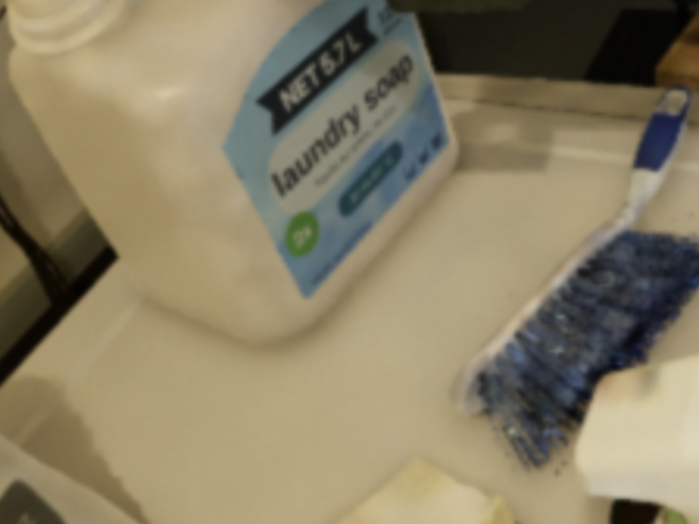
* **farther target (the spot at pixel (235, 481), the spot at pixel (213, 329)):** the spot at pixel (213, 329)
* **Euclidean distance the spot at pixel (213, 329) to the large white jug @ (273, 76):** 18 cm
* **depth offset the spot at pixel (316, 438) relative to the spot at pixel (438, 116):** -10 cm
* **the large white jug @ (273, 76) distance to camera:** 45 cm
